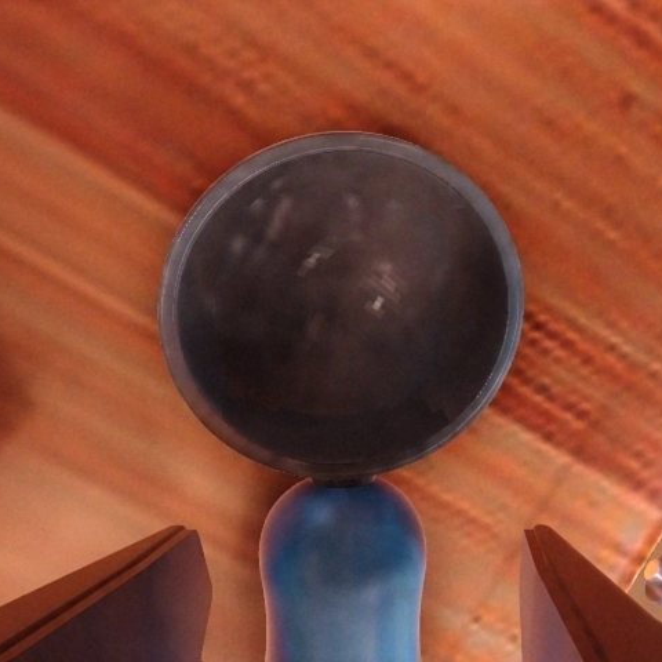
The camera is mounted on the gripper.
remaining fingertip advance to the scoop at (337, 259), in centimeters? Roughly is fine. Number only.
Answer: 3
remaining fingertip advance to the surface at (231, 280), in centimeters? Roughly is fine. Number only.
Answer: 2
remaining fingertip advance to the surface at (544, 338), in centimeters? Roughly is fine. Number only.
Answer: 3
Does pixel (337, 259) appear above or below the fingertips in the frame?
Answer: Above.
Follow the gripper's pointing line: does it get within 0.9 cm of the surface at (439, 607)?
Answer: No.
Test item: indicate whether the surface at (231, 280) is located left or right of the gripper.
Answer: left
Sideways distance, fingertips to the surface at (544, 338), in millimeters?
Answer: right by 20
